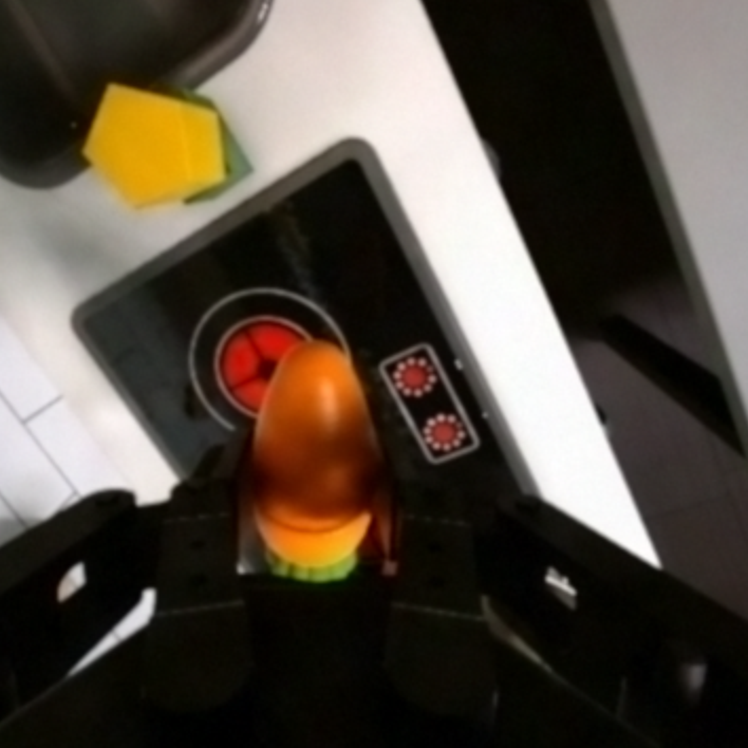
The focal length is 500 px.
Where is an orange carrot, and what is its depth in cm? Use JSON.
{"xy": [318, 417], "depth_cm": 11.8}
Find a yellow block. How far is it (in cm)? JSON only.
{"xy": [136, 129], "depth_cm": 16.8}
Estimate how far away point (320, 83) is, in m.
0.224
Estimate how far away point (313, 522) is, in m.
0.131
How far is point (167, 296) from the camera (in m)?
0.268
